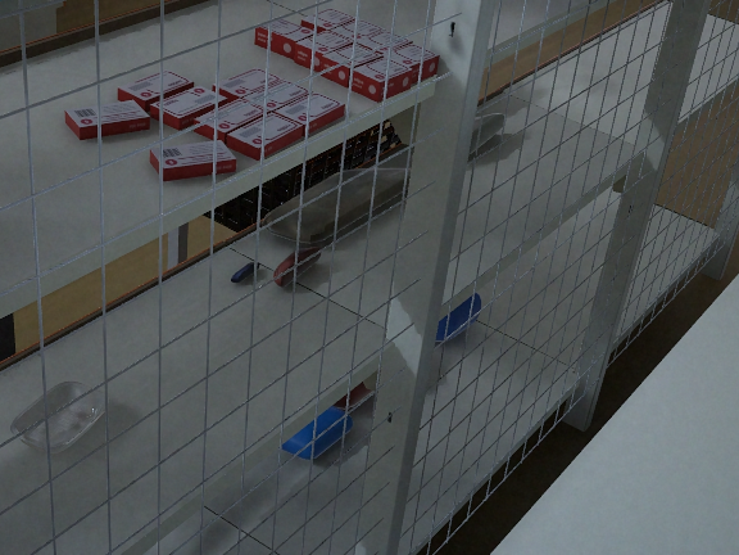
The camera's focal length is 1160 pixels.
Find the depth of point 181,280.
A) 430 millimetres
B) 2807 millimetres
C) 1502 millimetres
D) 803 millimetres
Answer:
C)
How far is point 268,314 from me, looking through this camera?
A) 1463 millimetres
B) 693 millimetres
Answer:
A)
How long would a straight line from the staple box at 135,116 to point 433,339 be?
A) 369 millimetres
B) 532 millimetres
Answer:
B)
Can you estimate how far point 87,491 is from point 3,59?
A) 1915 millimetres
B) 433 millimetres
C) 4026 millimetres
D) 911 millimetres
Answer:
B)
